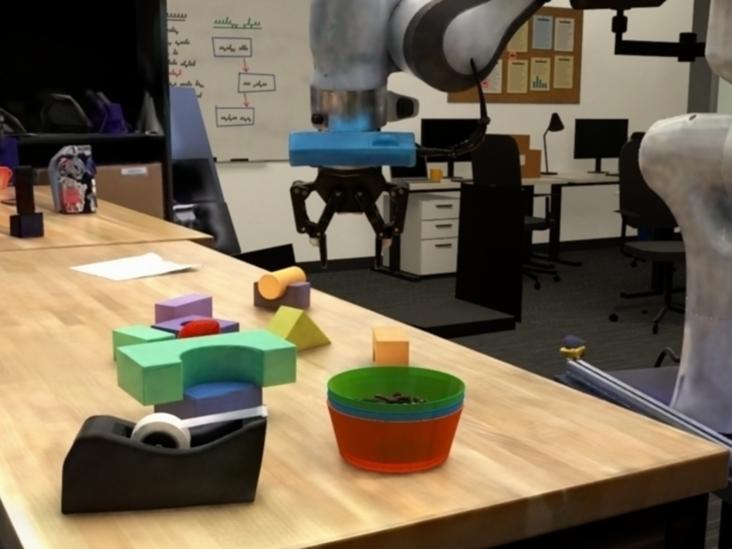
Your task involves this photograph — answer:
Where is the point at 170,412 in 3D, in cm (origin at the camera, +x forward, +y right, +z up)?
(93.1, -18.4, -12.9)

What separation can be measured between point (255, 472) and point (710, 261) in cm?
69.8

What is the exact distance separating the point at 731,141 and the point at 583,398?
38.0cm

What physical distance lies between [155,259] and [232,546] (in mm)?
1256

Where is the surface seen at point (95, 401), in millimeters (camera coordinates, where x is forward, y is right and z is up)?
(1012, -276, -130)

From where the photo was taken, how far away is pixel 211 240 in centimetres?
222.1

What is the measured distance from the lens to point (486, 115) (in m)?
1.02

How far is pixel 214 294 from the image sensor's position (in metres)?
1.58

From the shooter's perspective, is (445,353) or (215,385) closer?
(215,385)

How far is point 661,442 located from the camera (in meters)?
0.90

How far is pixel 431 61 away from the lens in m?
1.03

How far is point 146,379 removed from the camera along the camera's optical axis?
0.87 metres

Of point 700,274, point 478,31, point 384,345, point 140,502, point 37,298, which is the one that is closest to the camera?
point 140,502

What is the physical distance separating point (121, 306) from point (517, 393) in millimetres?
684

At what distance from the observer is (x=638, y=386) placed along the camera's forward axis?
1.46 meters

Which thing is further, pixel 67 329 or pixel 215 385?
pixel 67 329

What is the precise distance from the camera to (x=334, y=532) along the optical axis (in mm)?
707
